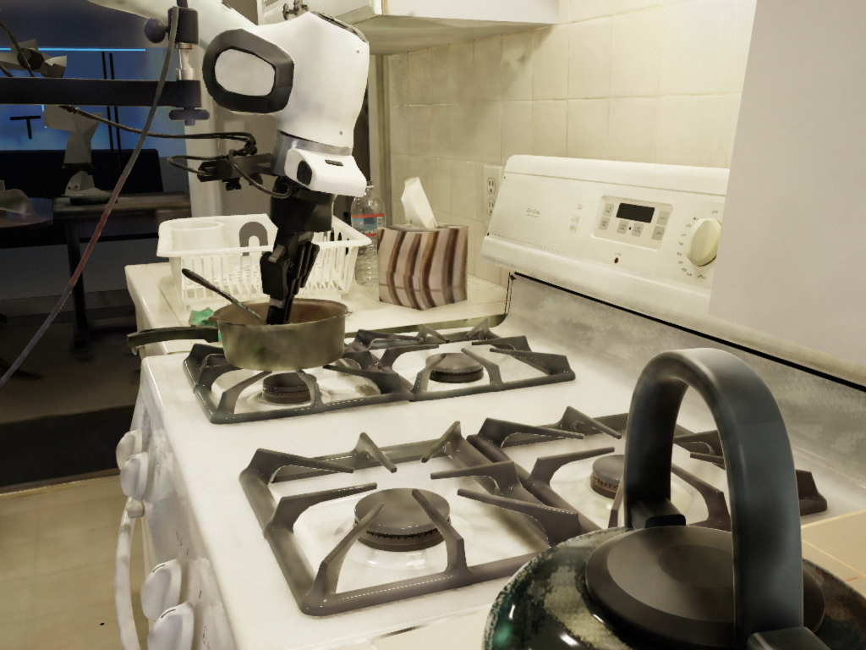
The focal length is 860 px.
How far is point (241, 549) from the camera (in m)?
0.653
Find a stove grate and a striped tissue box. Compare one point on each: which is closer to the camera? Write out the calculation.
Stove grate: at (282, 537), depth: about 66.0 cm
Striped tissue box: at (420, 252), depth: about 139.6 cm
Compare the depths: 66.0 < 139.6
Answer: stove grate
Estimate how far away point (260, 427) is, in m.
0.920
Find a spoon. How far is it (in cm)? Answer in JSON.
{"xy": [192, 274], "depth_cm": 108.4}
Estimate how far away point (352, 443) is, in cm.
87.9
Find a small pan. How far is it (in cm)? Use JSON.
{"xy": [261, 349], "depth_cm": 100.5}
